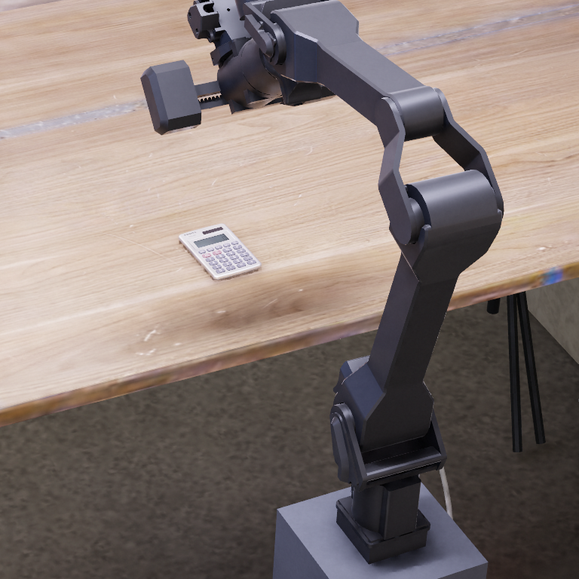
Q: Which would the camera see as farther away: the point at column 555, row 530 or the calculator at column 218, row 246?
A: the point at column 555, row 530
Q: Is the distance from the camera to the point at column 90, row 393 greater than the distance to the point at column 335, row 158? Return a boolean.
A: false
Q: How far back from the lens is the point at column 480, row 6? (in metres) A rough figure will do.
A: about 2.8 m
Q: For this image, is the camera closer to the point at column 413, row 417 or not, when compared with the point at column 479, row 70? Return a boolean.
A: true
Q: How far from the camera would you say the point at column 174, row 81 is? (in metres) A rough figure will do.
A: about 2.0 m
